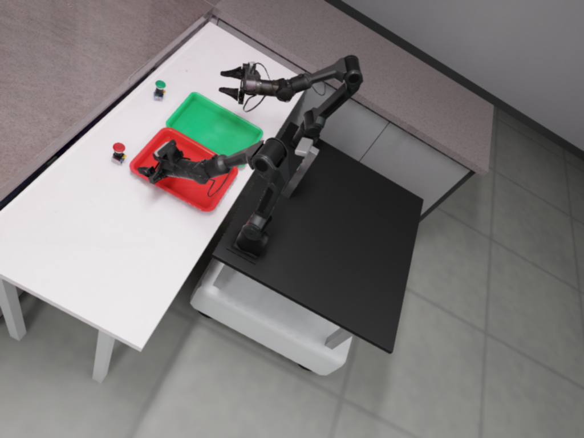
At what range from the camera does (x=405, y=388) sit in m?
2.31

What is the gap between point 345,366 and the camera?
7.380ft

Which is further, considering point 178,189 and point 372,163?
point 372,163

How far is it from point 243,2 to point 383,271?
1.43 metres

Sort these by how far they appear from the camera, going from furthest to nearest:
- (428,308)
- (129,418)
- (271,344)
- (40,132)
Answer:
(428,308) → (271,344) → (129,418) → (40,132)

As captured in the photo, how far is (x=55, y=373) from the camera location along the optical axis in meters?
1.75

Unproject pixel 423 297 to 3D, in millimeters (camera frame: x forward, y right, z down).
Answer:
(2694, 797, 479)

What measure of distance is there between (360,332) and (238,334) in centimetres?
80.9

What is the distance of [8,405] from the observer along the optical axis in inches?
64.54

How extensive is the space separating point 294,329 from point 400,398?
0.78 metres

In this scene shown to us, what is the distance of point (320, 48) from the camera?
7.108 ft

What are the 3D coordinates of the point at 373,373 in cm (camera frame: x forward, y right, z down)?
(228.9, 42.1, 79.7)

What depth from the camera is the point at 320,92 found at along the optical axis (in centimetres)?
217.8

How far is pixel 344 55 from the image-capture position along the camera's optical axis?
221.5 cm

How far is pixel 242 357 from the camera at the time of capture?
6.796ft

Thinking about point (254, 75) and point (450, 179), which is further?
point (450, 179)

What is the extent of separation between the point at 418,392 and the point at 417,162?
1.20m
